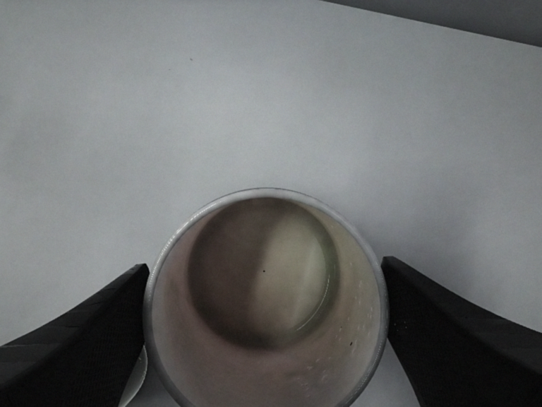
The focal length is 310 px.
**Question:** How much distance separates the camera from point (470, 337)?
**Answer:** Approximately 7.0 cm

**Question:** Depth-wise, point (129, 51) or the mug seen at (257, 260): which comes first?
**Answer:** The mug seen at (257, 260)

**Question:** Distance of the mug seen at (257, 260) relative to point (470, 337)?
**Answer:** Approximately 12.7 cm

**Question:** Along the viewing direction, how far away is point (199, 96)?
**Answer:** Approximately 24.4 cm

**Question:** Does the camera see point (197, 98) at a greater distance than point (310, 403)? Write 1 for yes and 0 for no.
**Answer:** 1

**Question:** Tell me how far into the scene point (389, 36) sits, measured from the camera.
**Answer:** Approximately 23.9 cm

